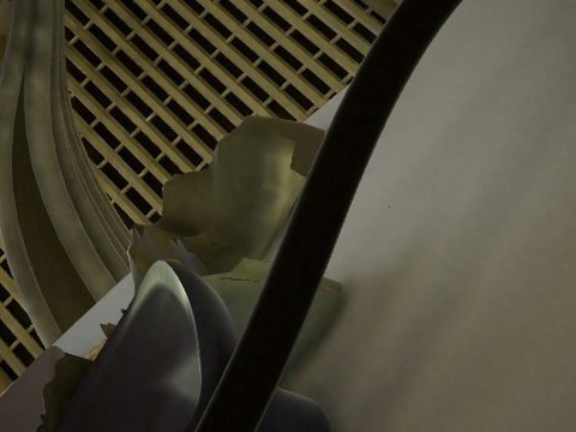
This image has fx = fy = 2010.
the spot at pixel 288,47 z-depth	1.58 metres
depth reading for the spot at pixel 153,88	1.63 metres
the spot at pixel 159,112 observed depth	1.63 metres
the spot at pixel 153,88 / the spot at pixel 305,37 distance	0.14 metres
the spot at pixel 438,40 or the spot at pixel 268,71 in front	the spot at pixel 438,40
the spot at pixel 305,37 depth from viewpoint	1.58 metres
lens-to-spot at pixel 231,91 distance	1.62 metres
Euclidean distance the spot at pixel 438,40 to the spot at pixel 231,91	0.83 metres
